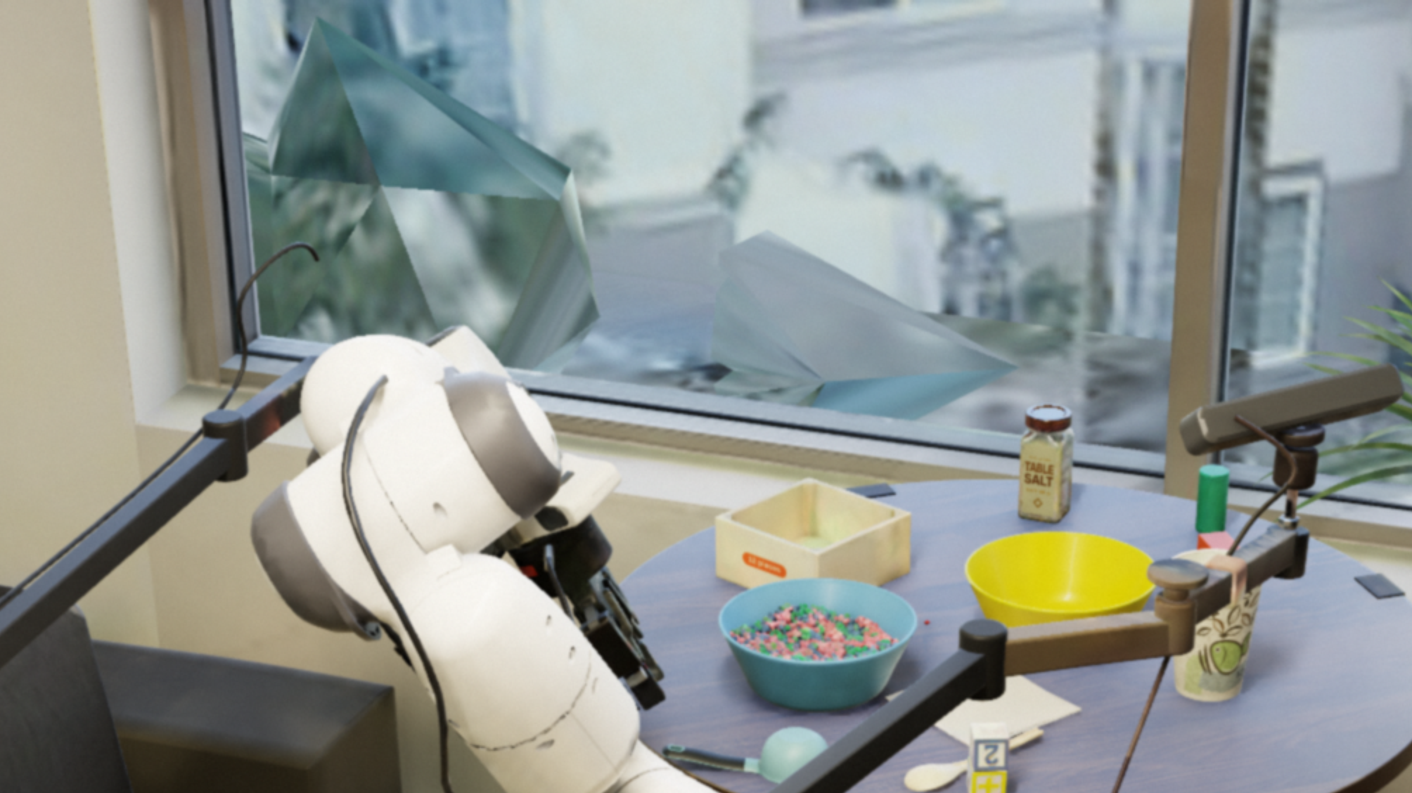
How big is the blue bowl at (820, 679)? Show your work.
True size: about 15.5 cm
Opposite edges: (728, 645), (907, 645)
Size in pixels = 907 - 728 = 179 px
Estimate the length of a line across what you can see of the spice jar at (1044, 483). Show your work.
True size: about 9.1 cm
Opposite edges: (1043, 521), (1047, 431)
Size in pixels = sqrt((1047 - 1043)^2 + (521 - 431)^2) = 90 px
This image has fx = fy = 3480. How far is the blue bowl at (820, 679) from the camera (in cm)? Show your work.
Depth = focal length * true size / size in pixels = 3480 * 15.5 / 179 = 301.3 cm
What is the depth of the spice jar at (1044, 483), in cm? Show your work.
Depth = focal length * true size / size in pixels = 3480 * 9.1 / 90 = 351.9 cm
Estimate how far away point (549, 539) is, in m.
2.83
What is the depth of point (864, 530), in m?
3.24
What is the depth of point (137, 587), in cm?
436.2
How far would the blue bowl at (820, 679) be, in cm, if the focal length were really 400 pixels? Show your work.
Depth = focal length * true size / size in pixels = 400 * 15.5 / 179 = 34.6 cm
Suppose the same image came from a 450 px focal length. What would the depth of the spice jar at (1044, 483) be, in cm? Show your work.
Depth = focal length * true size / size in pixels = 450 * 9.1 / 90 = 45.5 cm
